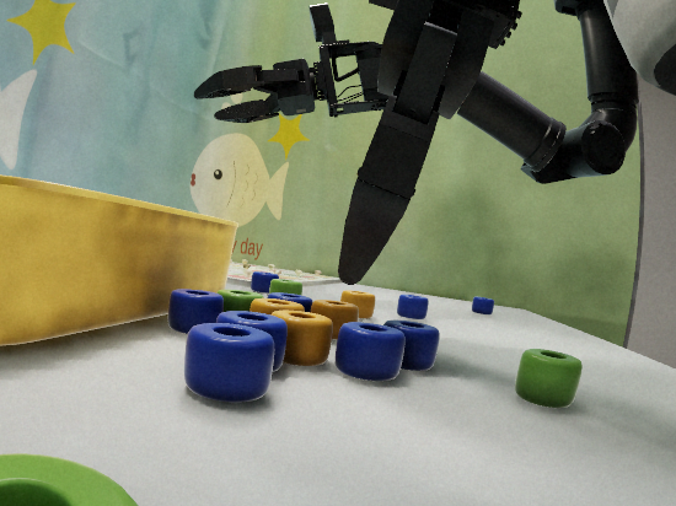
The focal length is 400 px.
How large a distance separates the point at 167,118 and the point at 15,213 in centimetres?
55.1

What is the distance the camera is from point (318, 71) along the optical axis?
51.2 centimetres

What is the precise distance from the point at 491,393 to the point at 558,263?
1.957ft

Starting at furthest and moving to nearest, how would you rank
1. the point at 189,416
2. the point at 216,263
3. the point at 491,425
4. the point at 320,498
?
the point at 216,263 → the point at 491,425 → the point at 189,416 → the point at 320,498

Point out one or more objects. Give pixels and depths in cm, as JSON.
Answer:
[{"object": "blue bead", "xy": [216, 346], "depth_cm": 10.6}, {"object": "green bead", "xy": [554, 372], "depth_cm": 13.6}]

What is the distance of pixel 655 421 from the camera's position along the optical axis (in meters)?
0.123

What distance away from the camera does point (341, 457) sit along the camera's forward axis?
0.287 feet

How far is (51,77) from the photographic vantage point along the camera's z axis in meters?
0.337

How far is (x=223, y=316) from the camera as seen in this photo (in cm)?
14.3

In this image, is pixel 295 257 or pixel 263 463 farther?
pixel 295 257

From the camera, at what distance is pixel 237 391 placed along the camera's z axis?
107mm

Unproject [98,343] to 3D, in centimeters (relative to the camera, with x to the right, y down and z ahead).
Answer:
(-9.6, 3.6, 13.9)

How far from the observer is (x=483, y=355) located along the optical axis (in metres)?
0.229

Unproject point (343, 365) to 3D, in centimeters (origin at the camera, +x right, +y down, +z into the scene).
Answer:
(0.3, 4.4, 15.4)

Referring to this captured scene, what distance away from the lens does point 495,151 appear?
66.6 cm

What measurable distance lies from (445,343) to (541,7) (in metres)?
0.775

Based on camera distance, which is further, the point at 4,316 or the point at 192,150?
the point at 192,150

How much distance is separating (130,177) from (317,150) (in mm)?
341
